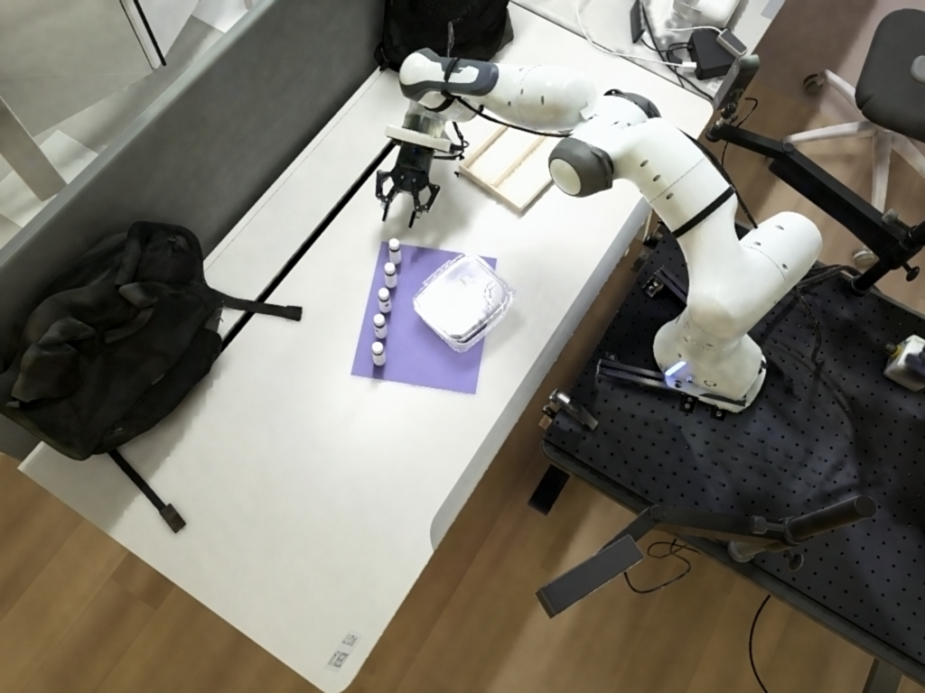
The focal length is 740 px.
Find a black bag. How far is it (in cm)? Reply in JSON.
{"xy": [91, 353], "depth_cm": 121.3}
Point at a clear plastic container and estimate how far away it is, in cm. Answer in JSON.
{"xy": [464, 287], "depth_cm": 155.5}
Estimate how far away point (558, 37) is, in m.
1.918
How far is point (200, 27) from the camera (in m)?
1.882
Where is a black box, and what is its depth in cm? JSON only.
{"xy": [711, 54], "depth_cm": 186.4}
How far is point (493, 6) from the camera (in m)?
1.806
